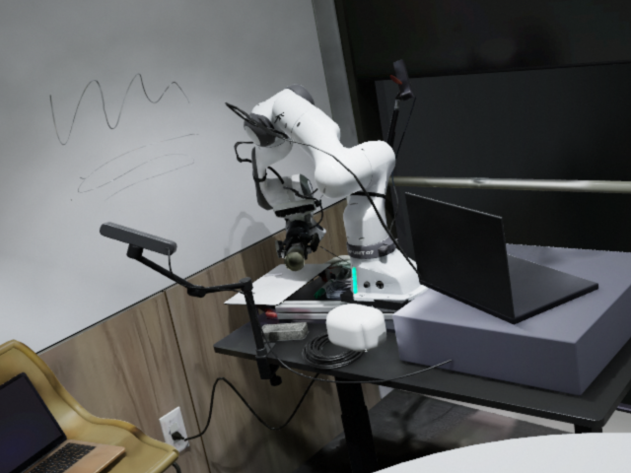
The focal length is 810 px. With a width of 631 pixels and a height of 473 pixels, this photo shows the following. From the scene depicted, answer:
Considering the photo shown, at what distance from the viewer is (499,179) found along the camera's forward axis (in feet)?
9.508

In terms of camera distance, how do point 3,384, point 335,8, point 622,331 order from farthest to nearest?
point 335,8
point 3,384
point 622,331

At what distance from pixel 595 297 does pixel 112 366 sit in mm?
1389

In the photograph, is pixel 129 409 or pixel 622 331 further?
pixel 129 409

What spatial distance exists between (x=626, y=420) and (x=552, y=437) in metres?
2.015

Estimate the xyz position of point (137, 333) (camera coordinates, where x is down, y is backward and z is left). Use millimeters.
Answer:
(297, -2448, 544)

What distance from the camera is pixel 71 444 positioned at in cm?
199.2

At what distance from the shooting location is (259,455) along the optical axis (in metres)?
2.895

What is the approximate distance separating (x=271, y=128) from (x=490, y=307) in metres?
0.797

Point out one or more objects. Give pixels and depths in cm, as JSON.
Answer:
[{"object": "black cable coil", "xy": [345, 361], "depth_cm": 194.3}, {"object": "white case", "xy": [346, 324], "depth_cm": 192.7}, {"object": "grey-purple box", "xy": [536, 352], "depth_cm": 164.6}, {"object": "grey rectangular block", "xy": [290, 328], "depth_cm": 213.4}, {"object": "gold laptop", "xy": [22, 454], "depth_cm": 193.0}]

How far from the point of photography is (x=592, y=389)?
1633 millimetres

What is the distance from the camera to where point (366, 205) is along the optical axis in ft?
6.877

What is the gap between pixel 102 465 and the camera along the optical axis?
185.4 cm

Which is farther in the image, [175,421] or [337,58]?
[337,58]

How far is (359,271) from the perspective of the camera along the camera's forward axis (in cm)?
212.3

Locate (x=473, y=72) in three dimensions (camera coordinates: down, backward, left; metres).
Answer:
(-0.565, -2.795, -0.544)

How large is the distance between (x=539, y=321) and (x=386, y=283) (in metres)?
0.492

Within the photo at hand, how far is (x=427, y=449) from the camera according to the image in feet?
9.930
